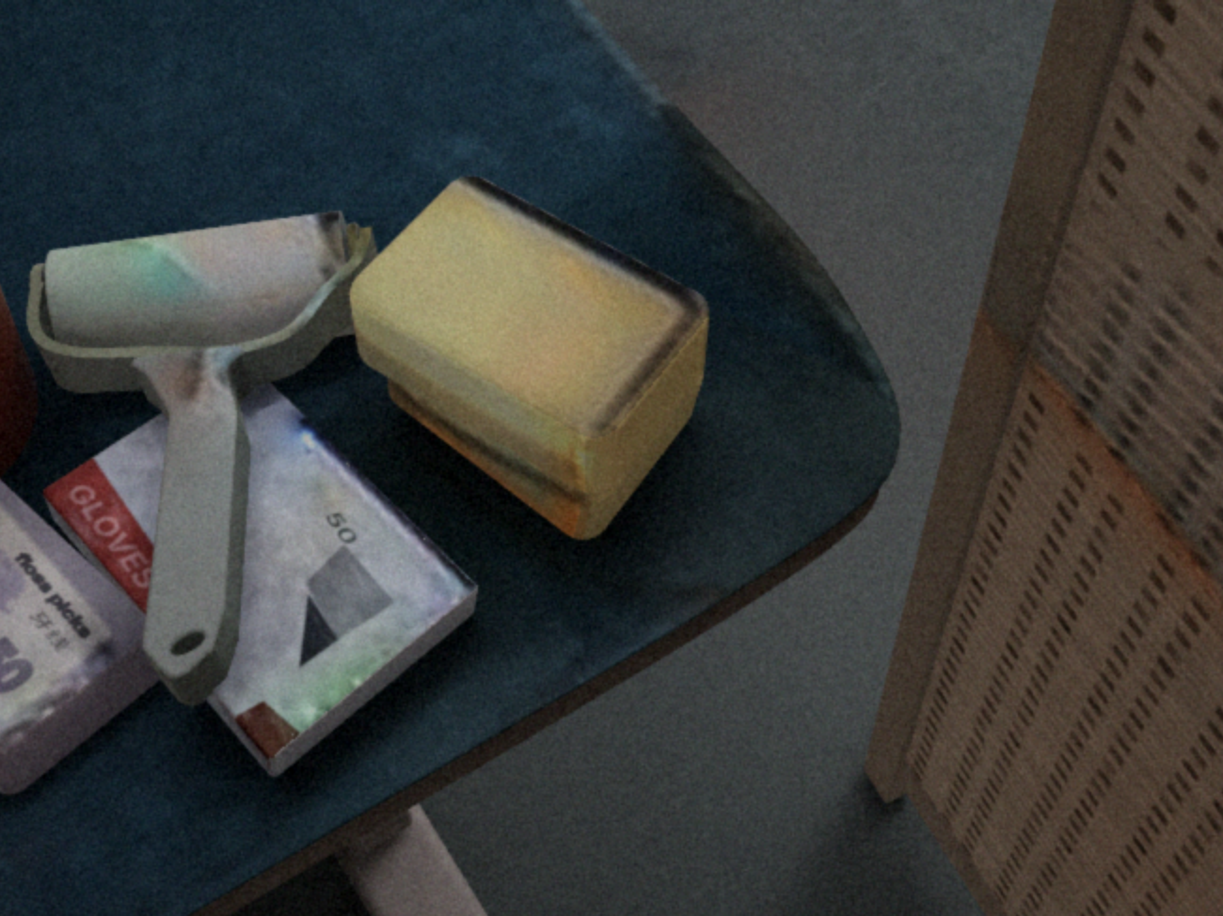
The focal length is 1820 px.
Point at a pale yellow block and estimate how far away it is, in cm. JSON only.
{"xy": [623, 362], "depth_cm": 58.5}
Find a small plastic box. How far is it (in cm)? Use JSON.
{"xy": [42, 638], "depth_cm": 58.0}
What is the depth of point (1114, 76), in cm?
67.4
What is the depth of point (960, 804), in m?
1.232
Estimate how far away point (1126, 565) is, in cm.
84.9
